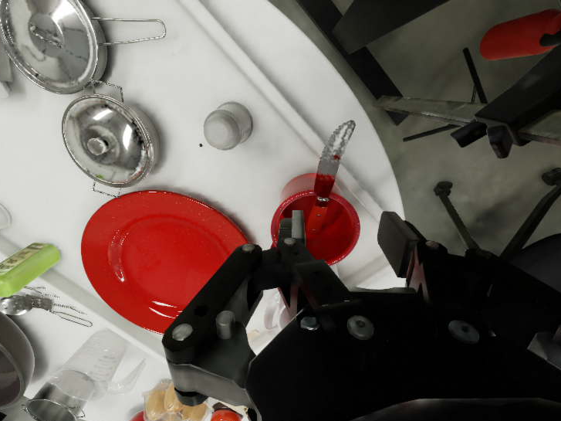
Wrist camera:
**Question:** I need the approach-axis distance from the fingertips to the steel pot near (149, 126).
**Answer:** approximately 0.158 meters

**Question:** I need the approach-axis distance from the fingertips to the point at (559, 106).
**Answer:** approximately 0.014 meters

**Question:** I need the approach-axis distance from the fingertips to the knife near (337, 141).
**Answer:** approximately 0.037 meters

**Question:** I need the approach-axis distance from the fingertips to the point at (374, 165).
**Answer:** approximately 0.178 meters

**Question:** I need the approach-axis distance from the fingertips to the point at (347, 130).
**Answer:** approximately 0.028 meters

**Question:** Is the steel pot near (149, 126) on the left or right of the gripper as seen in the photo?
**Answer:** left

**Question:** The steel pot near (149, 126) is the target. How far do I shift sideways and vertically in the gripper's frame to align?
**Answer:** 0.188 meters to the left, 0.037 meters up

